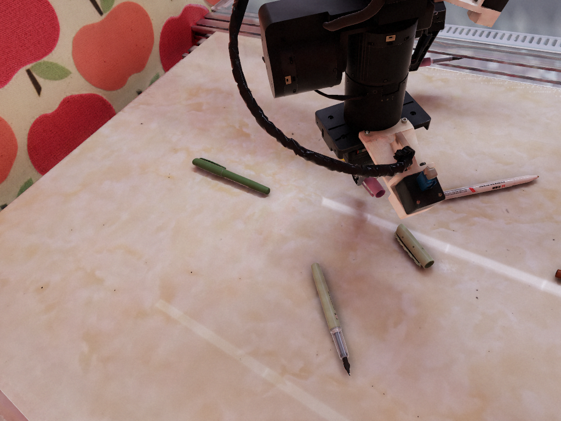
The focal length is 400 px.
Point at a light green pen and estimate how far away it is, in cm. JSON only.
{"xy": [327, 306], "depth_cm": 41.5}
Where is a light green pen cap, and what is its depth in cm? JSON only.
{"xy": [418, 247], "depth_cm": 43.7}
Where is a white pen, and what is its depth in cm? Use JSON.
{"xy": [459, 193], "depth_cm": 47.8}
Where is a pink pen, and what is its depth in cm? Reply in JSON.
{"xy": [427, 62], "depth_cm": 57.8}
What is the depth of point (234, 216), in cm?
53.1
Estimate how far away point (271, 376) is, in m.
0.393
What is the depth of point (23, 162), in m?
0.699
